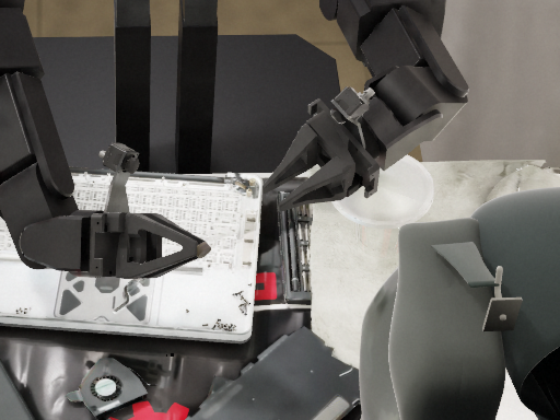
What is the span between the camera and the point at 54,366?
177.7 centimetres

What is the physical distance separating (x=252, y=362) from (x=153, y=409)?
0.401 feet

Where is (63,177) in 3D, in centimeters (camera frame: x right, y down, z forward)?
(-23.1, -3.4, 177.5)

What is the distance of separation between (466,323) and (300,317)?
22.29 inches

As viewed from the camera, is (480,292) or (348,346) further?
(348,346)

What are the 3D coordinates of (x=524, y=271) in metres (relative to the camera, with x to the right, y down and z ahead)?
(0.189, 0.048, 1.286)

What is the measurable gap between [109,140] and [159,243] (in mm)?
943

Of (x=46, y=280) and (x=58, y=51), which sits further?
(x=58, y=51)

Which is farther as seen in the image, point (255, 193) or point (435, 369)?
point (255, 193)

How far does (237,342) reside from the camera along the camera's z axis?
1.805m

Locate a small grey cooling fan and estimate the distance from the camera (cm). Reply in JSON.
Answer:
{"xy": [113, 384], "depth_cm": 175.7}

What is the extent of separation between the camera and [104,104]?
270.2 cm

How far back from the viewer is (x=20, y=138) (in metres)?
1.771

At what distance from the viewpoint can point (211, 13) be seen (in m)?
2.317

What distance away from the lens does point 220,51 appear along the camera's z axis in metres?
2.797

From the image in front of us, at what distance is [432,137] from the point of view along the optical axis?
5.904 feet

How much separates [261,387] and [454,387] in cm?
51.2

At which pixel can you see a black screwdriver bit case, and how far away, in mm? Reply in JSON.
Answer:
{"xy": [290, 286], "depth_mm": 1860}

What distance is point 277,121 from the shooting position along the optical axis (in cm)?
270.3
